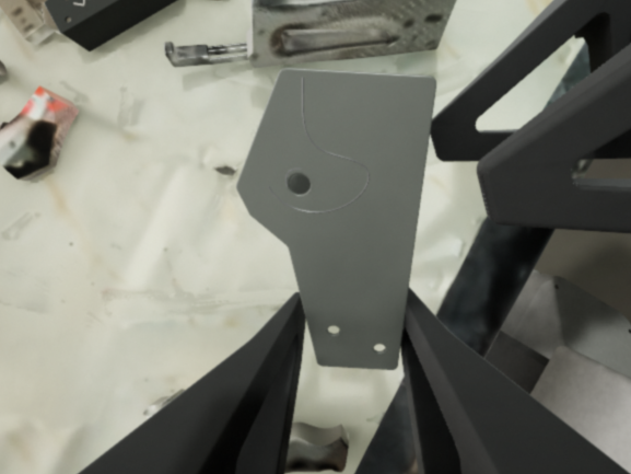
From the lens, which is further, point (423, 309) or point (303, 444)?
point (303, 444)

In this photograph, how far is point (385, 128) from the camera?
6.7 centimetres

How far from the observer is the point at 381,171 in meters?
0.07

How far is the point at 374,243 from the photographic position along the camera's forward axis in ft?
0.27

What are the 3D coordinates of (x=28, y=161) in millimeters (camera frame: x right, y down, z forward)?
(-219, -60, 250)

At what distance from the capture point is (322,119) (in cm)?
6.8

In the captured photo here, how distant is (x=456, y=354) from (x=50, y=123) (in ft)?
1.04

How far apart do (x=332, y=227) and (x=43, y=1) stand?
1.132 feet

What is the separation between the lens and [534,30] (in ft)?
0.26

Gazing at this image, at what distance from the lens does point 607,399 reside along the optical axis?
236 millimetres

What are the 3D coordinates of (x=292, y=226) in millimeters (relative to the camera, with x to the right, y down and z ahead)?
(-5, -3, 83)

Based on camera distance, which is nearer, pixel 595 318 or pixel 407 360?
pixel 407 360

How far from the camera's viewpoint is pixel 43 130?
0.25 meters

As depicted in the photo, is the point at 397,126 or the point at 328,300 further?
the point at 328,300

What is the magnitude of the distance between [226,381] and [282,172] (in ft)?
0.16

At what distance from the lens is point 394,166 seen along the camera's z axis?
0.233 ft
